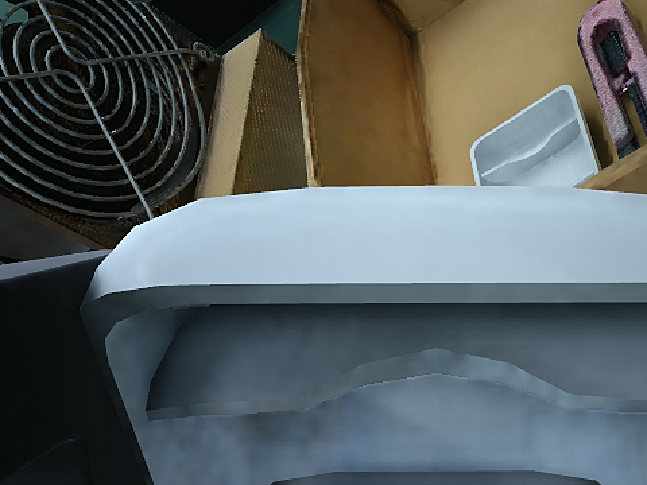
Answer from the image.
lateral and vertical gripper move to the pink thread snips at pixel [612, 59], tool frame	Right: 62 millimetres / down: 54 millimetres.
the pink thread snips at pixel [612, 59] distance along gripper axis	280 millimetres.
